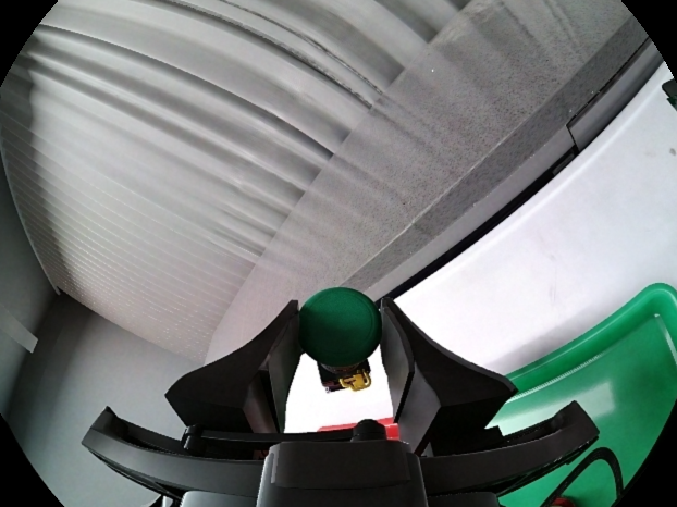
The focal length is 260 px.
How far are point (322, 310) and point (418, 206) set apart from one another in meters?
0.222

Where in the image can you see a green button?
[324,322]

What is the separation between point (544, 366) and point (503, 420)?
7.1 cm

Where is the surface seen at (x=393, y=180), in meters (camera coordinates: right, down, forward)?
(0.083, -0.111, 0.377)

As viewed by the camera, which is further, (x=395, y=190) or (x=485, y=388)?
(x=395, y=190)

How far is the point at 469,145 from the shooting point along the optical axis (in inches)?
9.77

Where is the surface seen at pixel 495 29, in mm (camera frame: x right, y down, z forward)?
(275, -390, 272)

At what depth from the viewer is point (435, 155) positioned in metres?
0.302

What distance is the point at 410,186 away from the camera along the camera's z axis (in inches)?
12.78

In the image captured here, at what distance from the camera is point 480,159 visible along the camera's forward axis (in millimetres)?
225

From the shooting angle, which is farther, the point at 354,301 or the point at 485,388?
the point at 354,301

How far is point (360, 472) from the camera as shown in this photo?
2.3 cm

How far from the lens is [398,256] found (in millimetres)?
327

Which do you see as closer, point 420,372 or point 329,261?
point 420,372

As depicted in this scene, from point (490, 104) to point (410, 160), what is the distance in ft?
0.477

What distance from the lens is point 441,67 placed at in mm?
401

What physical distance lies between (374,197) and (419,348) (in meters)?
0.353

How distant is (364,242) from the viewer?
0.372 meters
